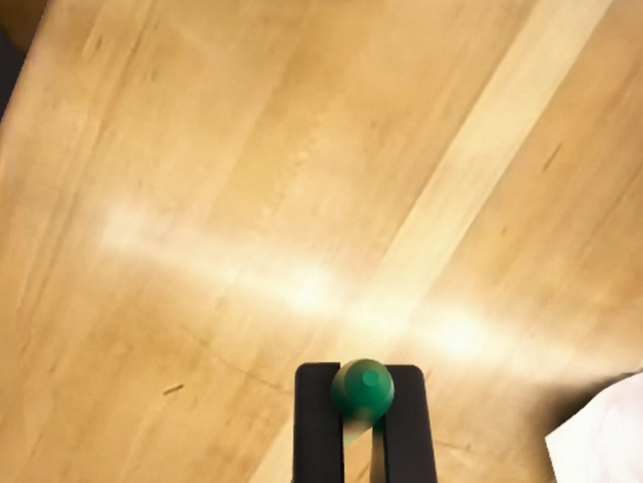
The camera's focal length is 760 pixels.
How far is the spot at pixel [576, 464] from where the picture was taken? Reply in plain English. The distance from the camera to the spot at pixel [576, 464] is 36.1 cm.
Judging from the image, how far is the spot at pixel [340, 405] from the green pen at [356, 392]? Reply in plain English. The Euclidean distance from the spot at pixel [340, 405] to the green pen at [356, 392] measures 0.9 cm.
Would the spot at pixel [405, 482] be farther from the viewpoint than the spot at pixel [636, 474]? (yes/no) No
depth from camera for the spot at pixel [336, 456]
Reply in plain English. The estimated depth of the spot at pixel [336, 456] from the camera is 10.0 cm.
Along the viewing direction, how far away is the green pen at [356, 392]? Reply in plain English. The green pen at [356, 392] appears at a camera distance of 9.4 cm.
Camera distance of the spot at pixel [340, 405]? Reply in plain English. Along the camera's viewing axis, the spot at pixel [340, 405] is 10.3 cm out.
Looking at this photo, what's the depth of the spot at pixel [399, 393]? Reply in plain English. The spot at pixel [399, 393] lies at roughly 10.8 cm from the camera.
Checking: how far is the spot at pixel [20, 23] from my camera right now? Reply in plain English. In camera coordinates, the spot at pixel [20, 23] has a depth of 62.2 cm.
